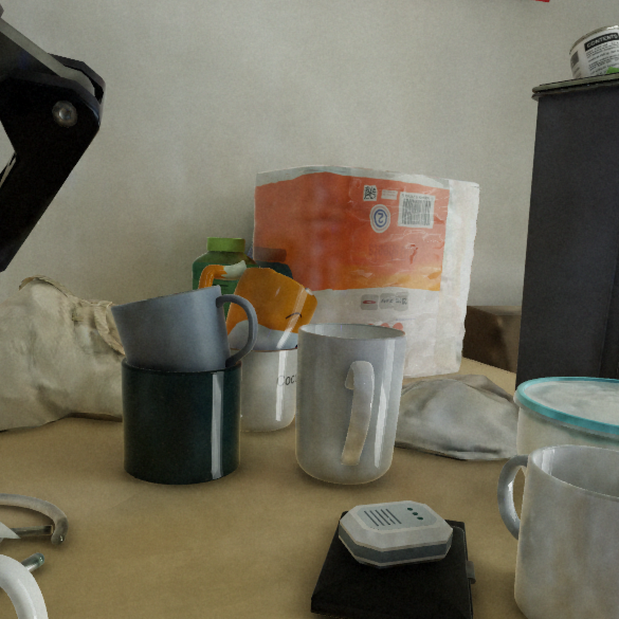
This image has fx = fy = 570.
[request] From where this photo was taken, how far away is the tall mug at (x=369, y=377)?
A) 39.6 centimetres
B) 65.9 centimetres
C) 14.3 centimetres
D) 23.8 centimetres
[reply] A
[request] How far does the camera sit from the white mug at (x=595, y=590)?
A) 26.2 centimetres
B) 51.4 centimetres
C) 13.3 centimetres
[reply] A
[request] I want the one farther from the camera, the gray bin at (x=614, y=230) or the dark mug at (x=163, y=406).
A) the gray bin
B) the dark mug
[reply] A
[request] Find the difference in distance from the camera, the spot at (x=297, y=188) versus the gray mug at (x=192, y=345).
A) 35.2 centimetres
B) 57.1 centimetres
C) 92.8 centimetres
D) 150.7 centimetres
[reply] A
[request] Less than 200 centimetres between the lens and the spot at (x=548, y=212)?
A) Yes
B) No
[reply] A
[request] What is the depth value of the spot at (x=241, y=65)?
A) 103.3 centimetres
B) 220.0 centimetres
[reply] A
